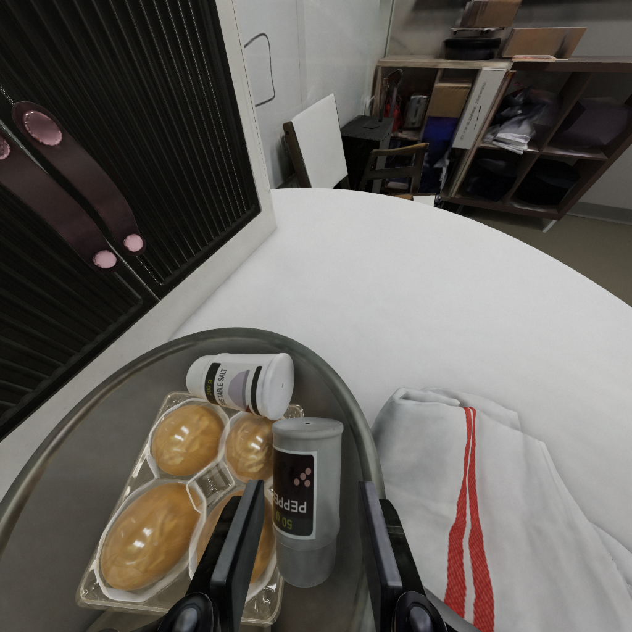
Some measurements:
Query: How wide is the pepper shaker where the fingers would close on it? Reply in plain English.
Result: The true width of the pepper shaker is 0.036 m.
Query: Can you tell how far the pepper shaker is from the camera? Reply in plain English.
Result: The estimated depth of the pepper shaker from the camera is 0.103 m.
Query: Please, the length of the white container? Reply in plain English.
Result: From one end to the other, the white container is roughly 0.074 m.
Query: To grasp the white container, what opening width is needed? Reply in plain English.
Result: Side to side, the width of the white container is about 0.037 m.
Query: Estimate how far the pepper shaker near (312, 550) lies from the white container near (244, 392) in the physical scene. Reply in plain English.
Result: The vector from the white container near (244, 392) to the pepper shaker near (312, 550) has a length of 0.084 m.
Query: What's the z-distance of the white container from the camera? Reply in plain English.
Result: The estimated depth of the white container from the camera is 0.133 m.
